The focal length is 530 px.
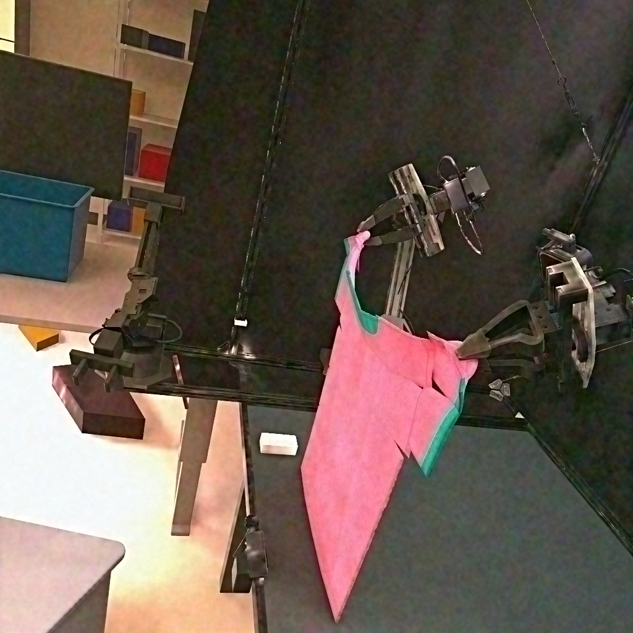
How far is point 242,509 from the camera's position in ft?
4.726

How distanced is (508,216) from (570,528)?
699 mm

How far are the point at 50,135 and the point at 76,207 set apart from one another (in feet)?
1.195

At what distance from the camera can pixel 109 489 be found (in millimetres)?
1824

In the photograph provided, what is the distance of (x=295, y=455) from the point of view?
1.027 m

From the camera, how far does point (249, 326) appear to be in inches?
50.84

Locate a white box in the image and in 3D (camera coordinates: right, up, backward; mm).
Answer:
[282,442], at (-65, -244, -1020)

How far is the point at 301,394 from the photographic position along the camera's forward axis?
1236mm

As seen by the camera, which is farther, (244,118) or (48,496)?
(48,496)

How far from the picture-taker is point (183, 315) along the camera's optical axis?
4.217ft

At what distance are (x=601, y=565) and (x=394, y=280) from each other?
0.683 m

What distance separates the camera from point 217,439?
220.5cm

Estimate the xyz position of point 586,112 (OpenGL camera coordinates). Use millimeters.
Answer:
(615, 464, -1201)

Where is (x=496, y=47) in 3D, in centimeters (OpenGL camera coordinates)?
(38.1, 56.8, -111.3)

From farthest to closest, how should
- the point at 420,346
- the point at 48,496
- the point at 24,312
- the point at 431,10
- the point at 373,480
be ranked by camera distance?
the point at 48,496, the point at 24,312, the point at 431,10, the point at 373,480, the point at 420,346

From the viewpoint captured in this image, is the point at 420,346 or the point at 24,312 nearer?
the point at 420,346

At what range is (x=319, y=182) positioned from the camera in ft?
3.808

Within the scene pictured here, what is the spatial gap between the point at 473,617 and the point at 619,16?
1214mm
